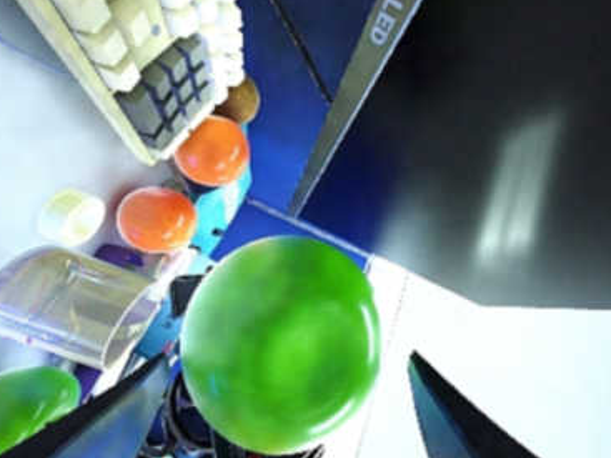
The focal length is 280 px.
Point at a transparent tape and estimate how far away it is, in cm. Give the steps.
Pixel: (59, 222)
Opposite edges: (59, 242), (81, 191)
Apparent size = √((81 − 59)² + (242 − 191)²) = 56 px
True size ≈ 4.4 cm
Depth = focal length × true size / apparent size = 280 × 4.4 / 56 = 22.0 cm
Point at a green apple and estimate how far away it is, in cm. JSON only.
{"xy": [258, 323], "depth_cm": 7.8}
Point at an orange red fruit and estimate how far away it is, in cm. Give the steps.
Pixel: (205, 150)
Opposite edges: (189, 178), (239, 128)
Apparent size = √((239 − 189)² + (178 − 128)²) = 71 px
True size ≈ 7.2 cm
Depth = focal length × true size / apparent size = 280 × 7.2 / 71 = 28.4 cm
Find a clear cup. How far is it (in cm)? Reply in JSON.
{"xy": [80, 312], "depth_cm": 20.4}
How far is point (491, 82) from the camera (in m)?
0.13
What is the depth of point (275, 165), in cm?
54.3
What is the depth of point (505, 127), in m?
0.15
